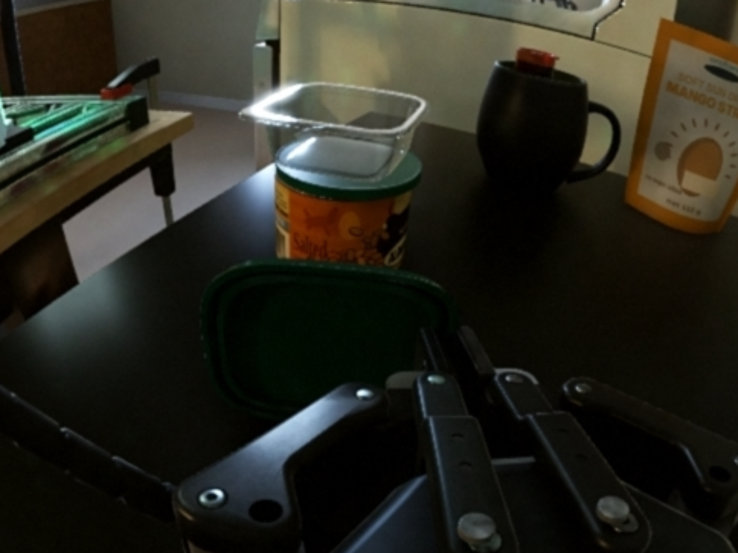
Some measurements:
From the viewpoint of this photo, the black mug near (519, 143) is 0.38 meters away.
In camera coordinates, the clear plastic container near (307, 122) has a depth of 0.23 meters.
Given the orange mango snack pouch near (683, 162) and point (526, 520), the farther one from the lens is the orange mango snack pouch near (683, 162).
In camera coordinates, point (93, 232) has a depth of 1.67 meters.
